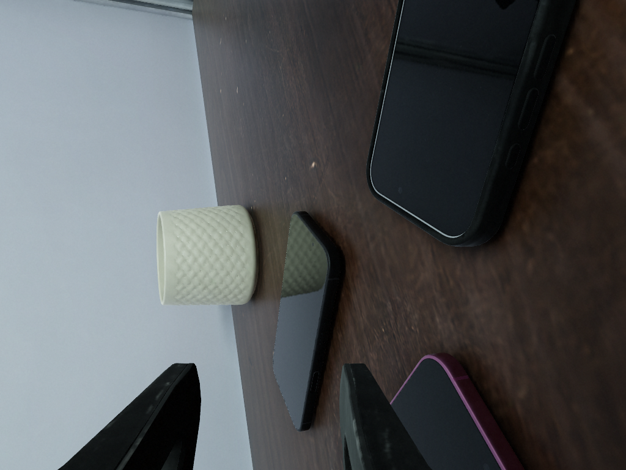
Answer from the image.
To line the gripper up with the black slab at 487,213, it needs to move 3 inches right.
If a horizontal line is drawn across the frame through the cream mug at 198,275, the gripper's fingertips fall below it.
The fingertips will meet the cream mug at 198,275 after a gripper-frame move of 4 inches left, 6 inches down and 10 inches forward.
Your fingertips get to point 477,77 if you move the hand 3 inches right, 2 inches up and 3 inches forward.
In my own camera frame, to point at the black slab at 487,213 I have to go up.
